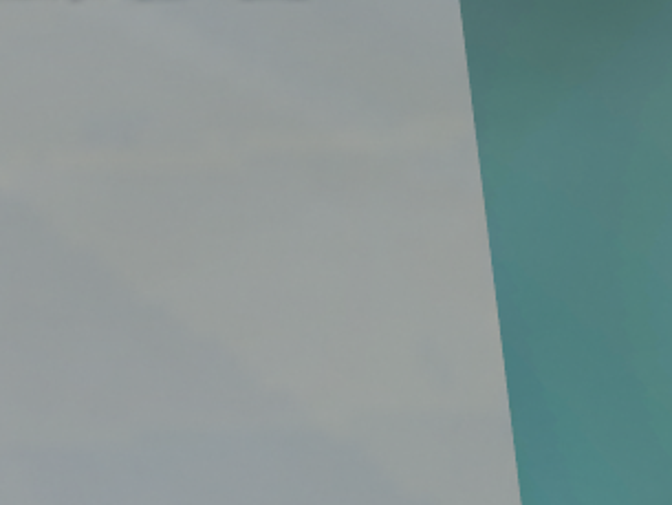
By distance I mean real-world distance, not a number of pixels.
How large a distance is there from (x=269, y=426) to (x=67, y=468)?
10mm

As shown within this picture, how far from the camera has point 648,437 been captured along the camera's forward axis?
44.7cm

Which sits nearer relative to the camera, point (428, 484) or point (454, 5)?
point (428, 484)

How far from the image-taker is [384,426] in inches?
3.19

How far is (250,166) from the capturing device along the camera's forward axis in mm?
98

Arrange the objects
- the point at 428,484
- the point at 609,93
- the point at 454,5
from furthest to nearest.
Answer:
the point at 609,93, the point at 454,5, the point at 428,484

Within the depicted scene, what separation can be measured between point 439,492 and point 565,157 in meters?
0.32

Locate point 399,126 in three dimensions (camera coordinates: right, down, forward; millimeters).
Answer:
(4, -8, 101)

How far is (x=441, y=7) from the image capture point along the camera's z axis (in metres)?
0.11

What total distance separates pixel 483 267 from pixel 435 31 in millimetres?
25

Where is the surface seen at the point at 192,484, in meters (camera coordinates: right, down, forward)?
(-0.007, 0.011, 0.078)

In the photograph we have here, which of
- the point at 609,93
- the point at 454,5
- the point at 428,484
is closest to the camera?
the point at 428,484

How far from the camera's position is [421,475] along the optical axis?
7.9 cm

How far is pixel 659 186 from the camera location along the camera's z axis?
39.3 cm

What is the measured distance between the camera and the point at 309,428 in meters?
0.08

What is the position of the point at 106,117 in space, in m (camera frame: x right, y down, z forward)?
(-0.015, -0.009, 0.102)

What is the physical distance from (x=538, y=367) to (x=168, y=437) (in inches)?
14.22

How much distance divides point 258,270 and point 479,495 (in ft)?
0.07

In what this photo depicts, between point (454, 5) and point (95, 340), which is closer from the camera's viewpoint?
point (95, 340)

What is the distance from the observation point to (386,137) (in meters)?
0.10

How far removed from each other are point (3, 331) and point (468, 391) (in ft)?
0.08

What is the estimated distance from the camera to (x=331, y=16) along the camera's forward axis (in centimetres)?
11.1
